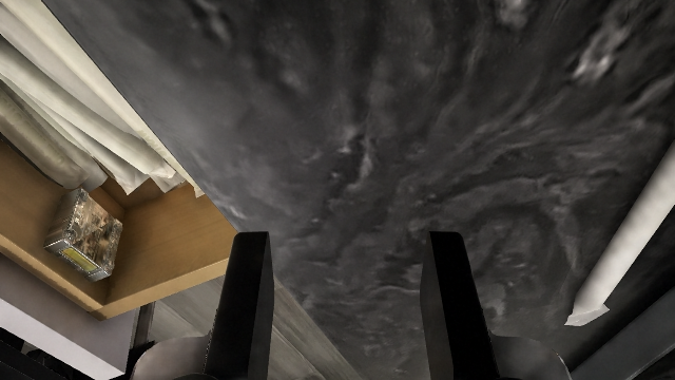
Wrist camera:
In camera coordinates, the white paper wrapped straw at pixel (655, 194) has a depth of 18.0 cm.
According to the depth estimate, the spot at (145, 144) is 28.0 cm from the camera.
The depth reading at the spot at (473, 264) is 20.5 cm.
